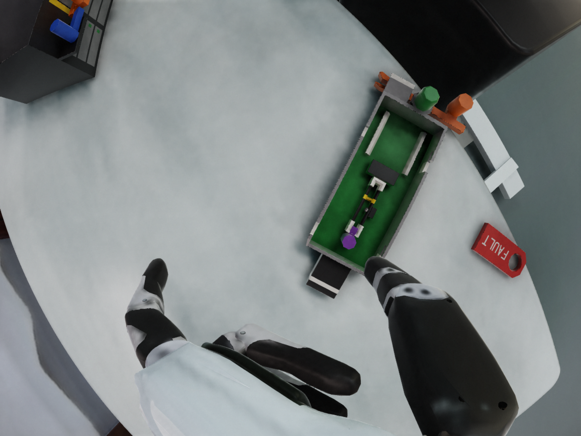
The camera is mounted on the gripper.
The distance from the camera to the spot at (278, 24) is 27.6 cm.
The distance from the camera to the tag near (492, 247) is 25.5 cm.
The distance from the camera to the spot at (386, 31) is 50.1 cm.
The distance from the camera to the spot at (487, 19) is 25.4 cm.
The distance from the camera to the spot at (359, 115) is 27.3 cm.
The distance from the camera to the spot at (52, 433) is 27.2 cm.
The straight-line distance between the tag near (492, 247) and the spot at (41, 417) is 67.4 cm.
As the crow flies, the spot at (52, 433) to the spot at (386, 31) is 96.2 cm.
